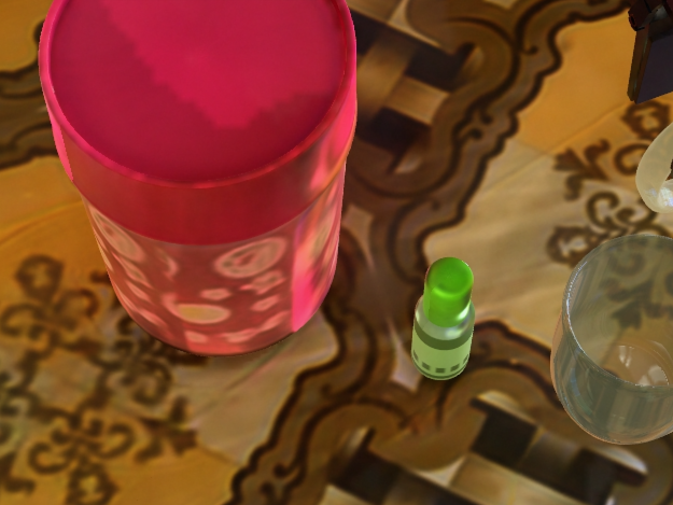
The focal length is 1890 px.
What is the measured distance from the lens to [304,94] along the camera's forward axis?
0.762m

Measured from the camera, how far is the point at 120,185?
0.751 metres

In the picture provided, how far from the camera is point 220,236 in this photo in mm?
777

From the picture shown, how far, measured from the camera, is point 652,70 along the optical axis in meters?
0.838

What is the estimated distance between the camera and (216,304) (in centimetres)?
84.9

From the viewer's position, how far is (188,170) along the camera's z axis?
0.747 metres

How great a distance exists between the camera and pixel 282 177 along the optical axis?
751mm

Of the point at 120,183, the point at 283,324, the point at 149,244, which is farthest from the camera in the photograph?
the point at 283,324

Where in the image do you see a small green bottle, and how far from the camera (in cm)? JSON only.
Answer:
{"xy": [448, 362], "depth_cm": 88.9}

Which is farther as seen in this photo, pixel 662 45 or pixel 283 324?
pixel 283 324

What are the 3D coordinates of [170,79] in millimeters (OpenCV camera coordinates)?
(-67, -70, 766)

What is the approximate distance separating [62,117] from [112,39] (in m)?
0.044

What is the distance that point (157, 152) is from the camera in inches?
29.56

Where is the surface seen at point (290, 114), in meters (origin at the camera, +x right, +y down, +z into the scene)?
(-0.019, -0.055, 0.758)

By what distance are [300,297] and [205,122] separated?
150 millimetres

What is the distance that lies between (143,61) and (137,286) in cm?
12.9

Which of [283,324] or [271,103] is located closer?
[271,103]

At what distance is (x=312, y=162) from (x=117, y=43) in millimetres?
94
